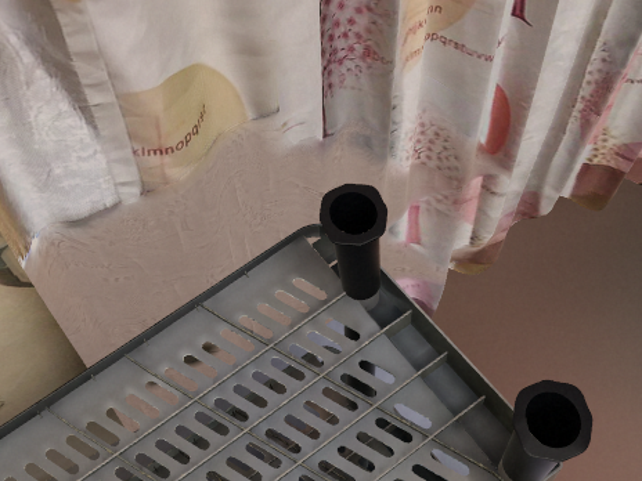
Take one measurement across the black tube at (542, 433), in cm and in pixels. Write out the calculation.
True span ≈ 4.5 cm
Opposite edges: (513, 427), (589, 444)
Span in pixels = √((589 − 513)² + (444 − 427)²) = 78 px
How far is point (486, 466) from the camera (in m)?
0.627
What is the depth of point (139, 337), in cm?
67.4
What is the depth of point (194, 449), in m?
0.646
